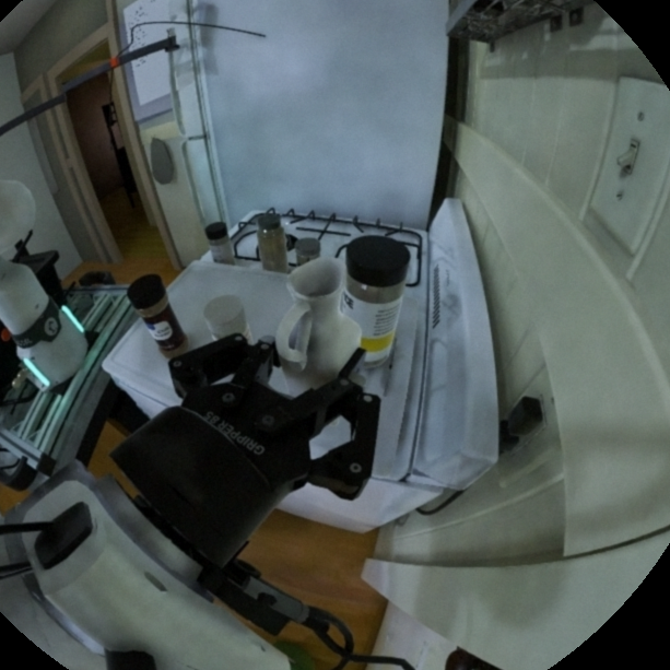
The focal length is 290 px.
[request] what's the real distance the chili powder jar located at (159, 324) to the freezer door located at (196, 121)
A. 26.4 cm
B. 70.1 cm
C. 43.0 cm
[reply] B
[request] What's the depth to the white ceramic jug located at (309, 330)?
A. 3.6 cm
B. 7.8 cm
C. 1.6 cm
D. 17.2 cm
[reply] D
[request] From this vantage point, how far off is the stove grate located at (419, 271)?
A. 58.3 cm
B. 85.4 cm
[reply] A
[request] Quick check: how far is the stove grate located at (419, 271) from the fridge door located at (207, 180)?
A. 38.9 cm
B. 127.1 cm
C. 70.4 cm
[reply] C
[request] Which of the freezer door located at (196, 121) and the chili powder jar located at (159, 324) is at the greater distance from the camera?
A. the freezer door
B. the chili powder jar
[reply] A
[request] Find the distance between the herb jar located at (270, 246) and the camera.
A. 85.6 cm
B. 50.7 cm
[reply] B
